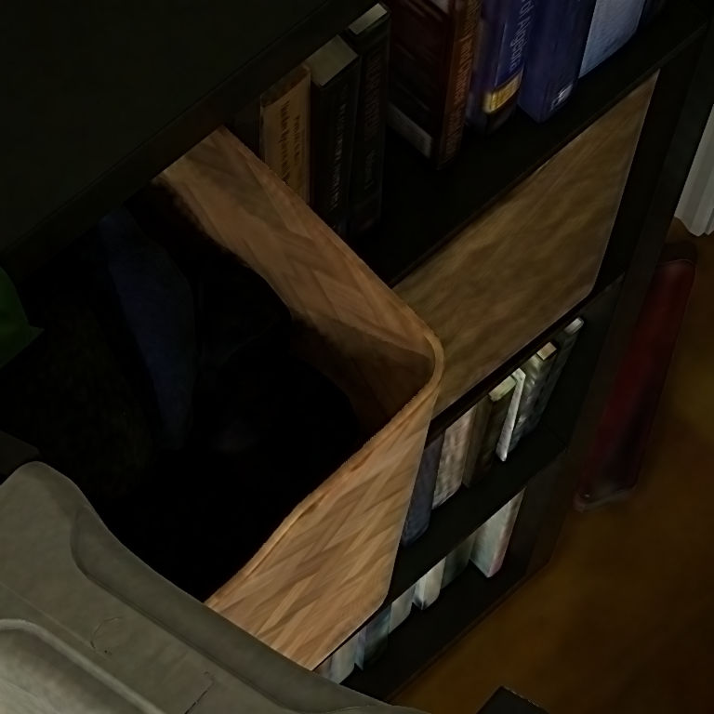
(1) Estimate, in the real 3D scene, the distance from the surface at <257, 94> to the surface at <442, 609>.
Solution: about 1.42 metres
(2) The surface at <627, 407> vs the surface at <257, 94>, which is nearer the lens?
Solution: the surface at <257, 94>
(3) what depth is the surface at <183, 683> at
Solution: about 0.69 metres
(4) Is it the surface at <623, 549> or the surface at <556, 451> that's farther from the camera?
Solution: the surface at <623, 549>
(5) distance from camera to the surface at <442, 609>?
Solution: about 2.43 metres
